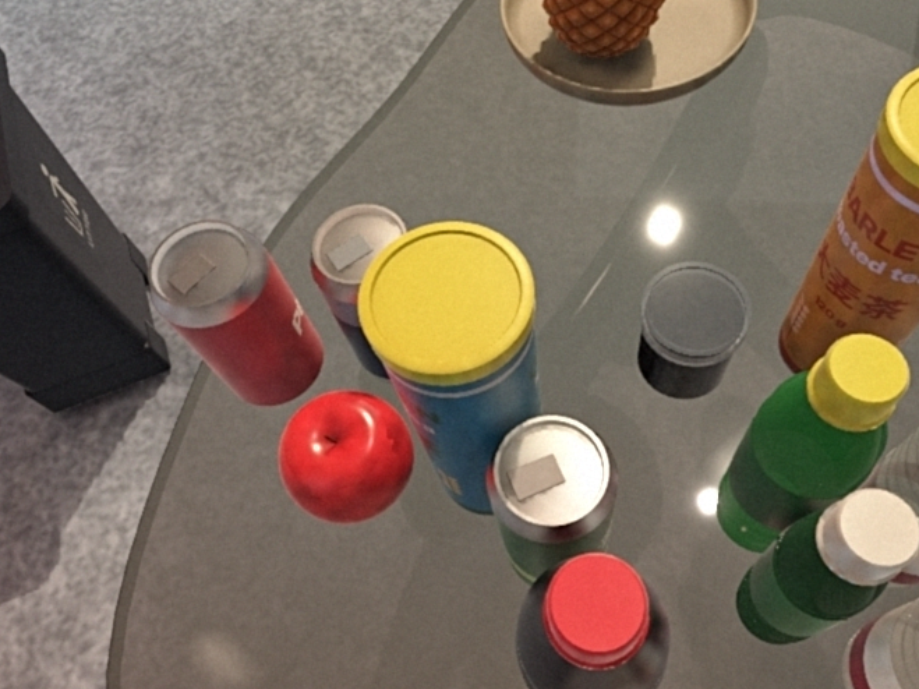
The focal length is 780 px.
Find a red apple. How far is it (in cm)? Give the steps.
Pixel: (342, 480)
Opposite edges: (278, 457), (414, 457)
Apparent span = 414 - 278 = 136 px
True span ~ 7.2 cm
Distance = focal length * true span / apparent span = 780 * 7.2 / 136 = 41.3 cm
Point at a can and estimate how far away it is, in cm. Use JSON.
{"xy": [261, 318], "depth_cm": 42.2}
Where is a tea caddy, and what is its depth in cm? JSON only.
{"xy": [451, 286], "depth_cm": 30.3}
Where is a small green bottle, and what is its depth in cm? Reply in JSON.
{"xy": [845, 537], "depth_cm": 27.9}
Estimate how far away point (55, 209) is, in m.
0.767
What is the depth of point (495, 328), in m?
0.293
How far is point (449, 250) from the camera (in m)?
0.310
